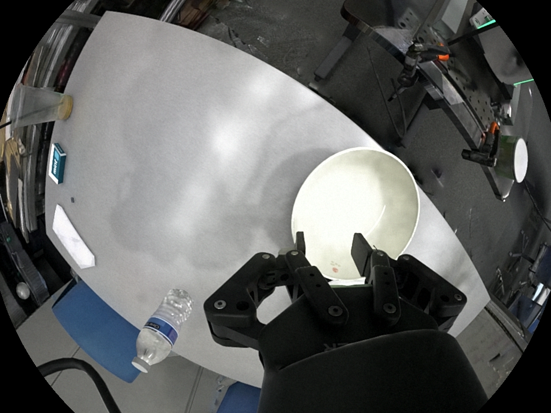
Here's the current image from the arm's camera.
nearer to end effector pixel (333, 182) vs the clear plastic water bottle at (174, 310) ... pixel (333, 182)
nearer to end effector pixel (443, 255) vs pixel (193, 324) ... pixel (443, 255)
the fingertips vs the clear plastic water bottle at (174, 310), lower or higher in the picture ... higher
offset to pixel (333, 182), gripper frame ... 2.2 cm right, 3.3 cm up and 12.0 cm forward
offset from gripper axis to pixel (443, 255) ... 30.4 cm right and 11.5 cm down
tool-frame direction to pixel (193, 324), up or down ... down
